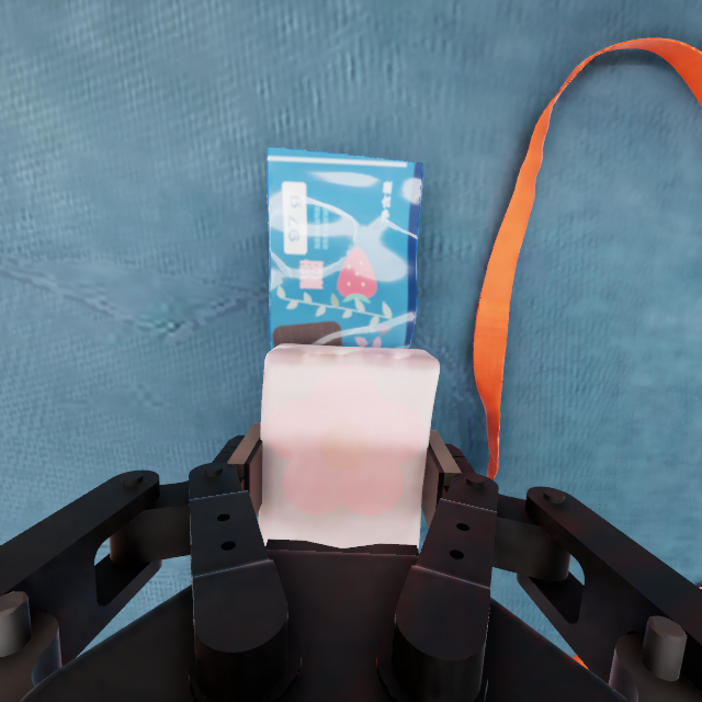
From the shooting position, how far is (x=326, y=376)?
0.129m

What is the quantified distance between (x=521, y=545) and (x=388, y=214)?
0.111m

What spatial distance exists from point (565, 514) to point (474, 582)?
0.141ft

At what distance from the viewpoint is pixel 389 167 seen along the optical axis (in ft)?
0.469

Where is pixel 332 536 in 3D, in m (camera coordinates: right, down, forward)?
(-0.006, 0.062, 0.137)

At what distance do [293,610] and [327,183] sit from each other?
0.418 feet

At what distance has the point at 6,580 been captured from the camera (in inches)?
2.66

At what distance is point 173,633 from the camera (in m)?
0.060

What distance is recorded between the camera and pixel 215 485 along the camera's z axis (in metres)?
0.101

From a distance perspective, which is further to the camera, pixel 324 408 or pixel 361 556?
pixel 324 408

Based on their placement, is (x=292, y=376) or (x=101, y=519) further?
(x=292, y=376)

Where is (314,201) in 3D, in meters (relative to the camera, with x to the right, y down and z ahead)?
(-0.013, -0.053, 0.144)

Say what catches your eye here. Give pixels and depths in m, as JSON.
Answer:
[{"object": "blue box", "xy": [364, 248], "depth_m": 0.148}, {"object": "orange lanyard", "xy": [488, 346], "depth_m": 0.188}]

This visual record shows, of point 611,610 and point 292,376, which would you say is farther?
point 292,376

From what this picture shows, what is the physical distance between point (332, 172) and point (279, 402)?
0.081 metres

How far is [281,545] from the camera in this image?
8.3 centimetres

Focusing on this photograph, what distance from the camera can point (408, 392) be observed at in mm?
129

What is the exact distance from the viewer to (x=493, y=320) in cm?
19.0
